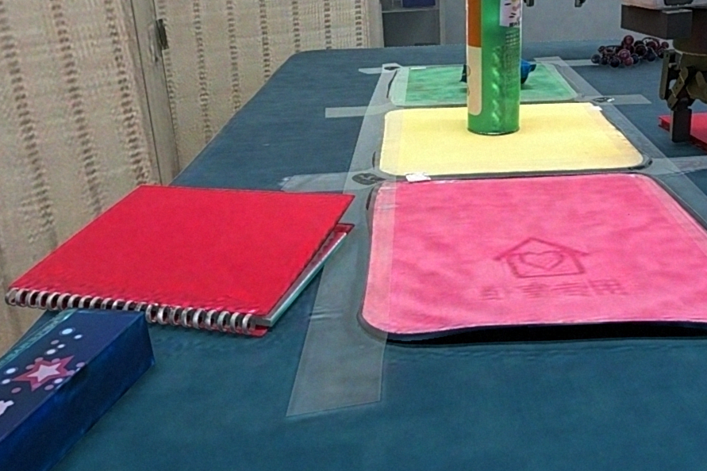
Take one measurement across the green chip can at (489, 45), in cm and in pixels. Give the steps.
True size ≈ 6.5 cm
Endpoints: (466, 45), (521, 45)
Apparent size = 521 − 466 = 55 px
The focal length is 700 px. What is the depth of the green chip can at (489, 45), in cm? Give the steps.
Depth = focal length × true size / apparent size = 700 × 6.5 / 55 = 82.7 cm
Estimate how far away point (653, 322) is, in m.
0.444
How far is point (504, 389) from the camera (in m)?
0.404
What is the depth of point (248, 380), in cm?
42.4
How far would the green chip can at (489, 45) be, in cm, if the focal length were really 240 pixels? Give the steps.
Depth = focal length × true size / apparent size = 240 × 6.5 / 55 = 28.4 cm
